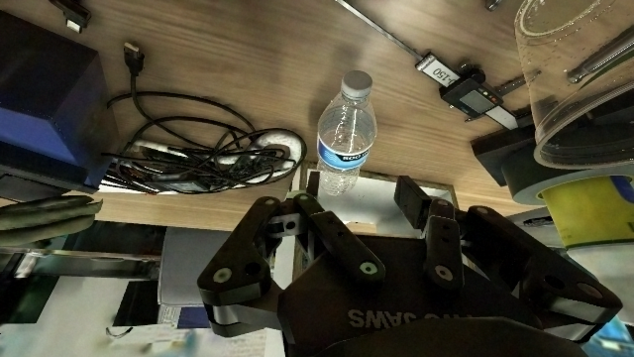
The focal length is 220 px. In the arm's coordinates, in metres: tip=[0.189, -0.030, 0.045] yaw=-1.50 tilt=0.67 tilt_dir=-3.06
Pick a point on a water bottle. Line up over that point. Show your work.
Water bottle: pixel (336, 148)
Where the gripper would land: (353, 119)
Error right in the image ~ -0.012 m
Error up in the image ~ -0.032 m
Image right, in the arm's axes = (cos(yaw), sin(yaw)) = (cos(-1.50), sin(-1.50)) = (0.071, -0.997)
Image up, in the arm's axes = (-sin(yaw), cos(yaw)) = (0.997, 0.071)
Move = error right * image right + error up * image up = -0.012 * (0.071, -0.997) + (-0.032) * (0.997, 0.071) = (-0.033, 0.010) m
Target = tip + move = (0.189, -0.030) + (-0.033, 0.010) = (0.156, -0.020) m
Length of the move = sqrt((-0.033)**2 + 0.010**2) = 0.034 m
Lined up before the move (within 0.02 m)? 0.034 >= 0.02, so no
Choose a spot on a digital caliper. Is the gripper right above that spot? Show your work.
Digital caliper: pixel (483, 100)
Where the gripper would land: (353, 119)
Error right in the image ~ 0.136 m
Error up in the image ~ -0.008 m, after correcting for the viewing angle (in raw pixels, the point is above the landing spot)
Image right, in the arm's axes = (cos(yaw), sin(yaw)) = (cos(-1.50), sin(-1.50)) = (0.071, -0.997)
Image up, in the arm's axes = (-sin(yaw), cos(yaw)) = (0.997, 0.071)
Move = error right * image right + error up * image up = 0.136 * (0.071, -0.997) + (-0.008) * (0.997, 0.071) = (0.002, -0.136) m
Target = tip + move = (0.189, -0.030) + (0.002, -0.136) = (0.191, -0.166) m
Length of the move = sqrt(0.002**2 + (-0.136)**2) = 0.136 m
Lined up (within 0.02 m)? 0.136 >= 0.02, so no
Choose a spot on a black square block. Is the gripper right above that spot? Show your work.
Black square block: pixel (487, 156)
Where the gripper would land: (353, 119)
Error right in the image ~ 0.197 m
Error up in the image ~ -0.091 m
Image right, in the arm's axes = (cos(yaw), sin(yaw)) = (cos(-1.50), sin(-1.50)) = (0.071, -0.997)
Image up, in the arm's axes = (-sin(yaw), cos(yaw)) = (0.997, 0.071)
Move = error right * image right + error up * image up = 0.197 * (0.071, -0.997) + (-0.091) * (0.997, 0.071) = (-0.077, -0.203) m
Target = tip + move = (0.189, -0.030) + (-0.077, -0.203) = (0.112, -0.233) m
Length of the move = sqrt((-0.077)**2 + (-0.203)**2) = 0.217 m
Lined up (within 0.02 m)? 0.217 >= 0.02, so no
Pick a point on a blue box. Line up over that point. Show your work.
Blue box: pixel (68, 76)
Where the gripper would land: (353, 119)
Error right in the image ~ -0.242 m
Error up in the image ~ 0.024 m
Image right, in the arm's axes = (cos(yaw), sin(yaw)) = (cos(-1.50), sin(-1.50)) = (0.071, -0.997)
Image up, in the arm's axes = (-sin(yaw), cos(yaw)) = (0.997, 0.071)
Move = error right * image right + error up * image up = -0.242 * (0.071, -0.997) + 0.024 * (0.997, 0.071) = (0.007, 0.243) m
Target = tip + move = (0.189, -0.030) + (0.007, 0.243) = (0.196, 0.213) m
Length of the move = sqrt(0.007**2 + 0.243**2) = 0.243 m
Lined up before the move (within 0.02 m)? 0.243 >= 0.02, so no
